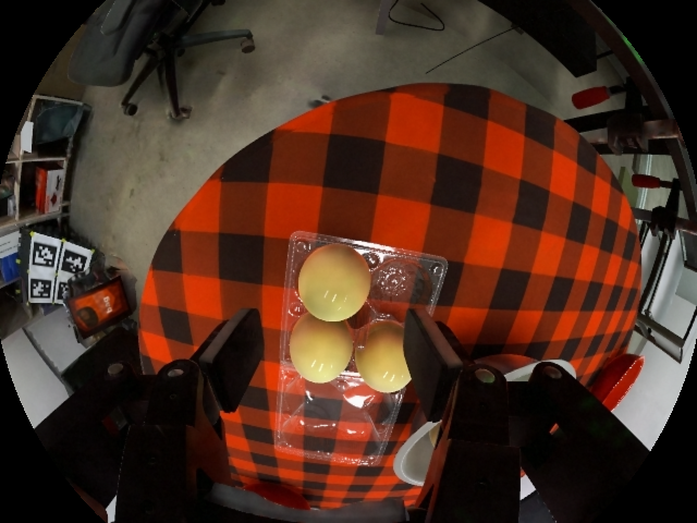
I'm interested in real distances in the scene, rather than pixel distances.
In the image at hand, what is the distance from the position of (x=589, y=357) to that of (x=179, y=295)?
1.830ft

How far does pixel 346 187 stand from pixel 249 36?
3.327 ft

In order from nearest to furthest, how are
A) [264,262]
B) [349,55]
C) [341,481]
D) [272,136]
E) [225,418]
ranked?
[272,136]
[264,262]
[225,418]
[341,481]
[349,55]

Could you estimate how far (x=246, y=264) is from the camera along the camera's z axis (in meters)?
0.186

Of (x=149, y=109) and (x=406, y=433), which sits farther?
(x=149, y=109)

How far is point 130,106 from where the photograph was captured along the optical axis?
68.0cm

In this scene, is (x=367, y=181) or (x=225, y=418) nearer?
(x=367, y=181)

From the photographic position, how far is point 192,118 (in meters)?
0.782

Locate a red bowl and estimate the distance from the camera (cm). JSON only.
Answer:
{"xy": [598, 381], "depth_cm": 23.7}

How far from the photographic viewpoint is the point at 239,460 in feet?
0.912

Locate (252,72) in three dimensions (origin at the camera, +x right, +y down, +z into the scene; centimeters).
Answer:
(-39.2, -76.9, 74.0)

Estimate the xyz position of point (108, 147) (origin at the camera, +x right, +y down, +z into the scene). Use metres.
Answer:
(-1.314, -0.623, 0.776)

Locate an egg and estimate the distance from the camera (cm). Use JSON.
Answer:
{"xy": [344, 294], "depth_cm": 12.2}

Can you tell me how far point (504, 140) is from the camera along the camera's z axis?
157mm

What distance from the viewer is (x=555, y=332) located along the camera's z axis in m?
0.212

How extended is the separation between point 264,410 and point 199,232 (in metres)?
0.204

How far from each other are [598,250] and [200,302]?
0.436 metres

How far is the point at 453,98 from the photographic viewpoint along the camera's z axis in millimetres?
149

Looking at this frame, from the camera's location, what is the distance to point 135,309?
3.386 ft
